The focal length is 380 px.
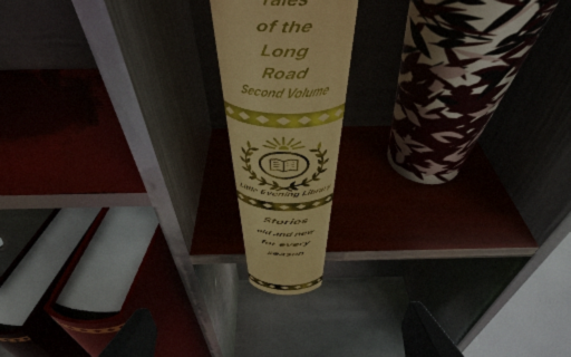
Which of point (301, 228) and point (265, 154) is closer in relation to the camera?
point (265, 154)

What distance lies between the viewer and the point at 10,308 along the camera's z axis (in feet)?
0.970

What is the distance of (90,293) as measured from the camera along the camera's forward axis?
0.249m

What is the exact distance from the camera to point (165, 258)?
0.297m

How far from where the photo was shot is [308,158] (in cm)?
15.6

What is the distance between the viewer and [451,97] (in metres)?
0.241

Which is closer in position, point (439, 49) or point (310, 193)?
point (310, 193)

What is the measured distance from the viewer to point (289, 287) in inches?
9.11

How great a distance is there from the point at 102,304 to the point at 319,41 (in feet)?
0.715

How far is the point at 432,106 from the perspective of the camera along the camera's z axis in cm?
25.2

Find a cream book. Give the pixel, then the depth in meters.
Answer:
(264, 54), 0.123 meters

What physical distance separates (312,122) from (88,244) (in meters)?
0.215

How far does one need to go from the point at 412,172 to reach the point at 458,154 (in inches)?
1.46

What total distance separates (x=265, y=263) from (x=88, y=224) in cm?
22.0

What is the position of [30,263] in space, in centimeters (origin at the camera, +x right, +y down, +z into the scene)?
(-21.8, 7.3, 32.3)

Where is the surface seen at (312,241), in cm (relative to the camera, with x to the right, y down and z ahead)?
(1.4, 3.3, 20.0)

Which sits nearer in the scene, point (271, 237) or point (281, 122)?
point (281, 122)

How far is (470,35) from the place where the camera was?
20.9 centimetres
